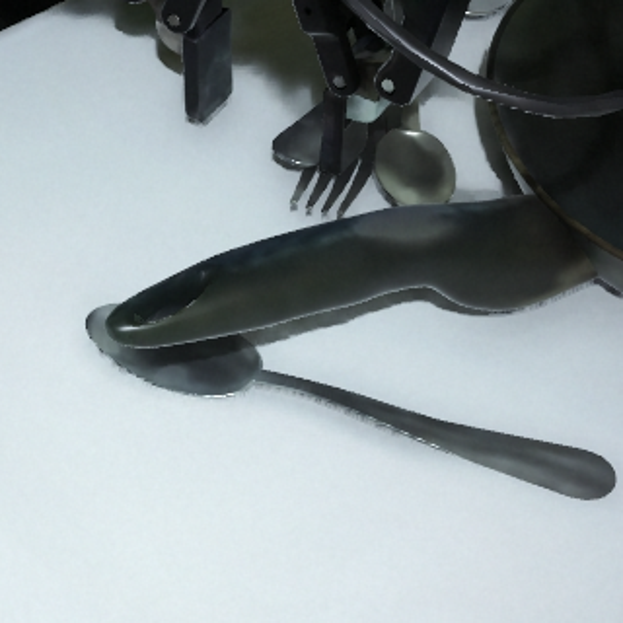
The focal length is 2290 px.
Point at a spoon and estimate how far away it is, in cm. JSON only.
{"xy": [493, 450], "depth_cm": 69.6}
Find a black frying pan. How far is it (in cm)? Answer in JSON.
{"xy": [265, 291], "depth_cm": 66.5}
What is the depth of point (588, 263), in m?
0.73
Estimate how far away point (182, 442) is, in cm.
70.6
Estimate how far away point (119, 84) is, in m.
0.83
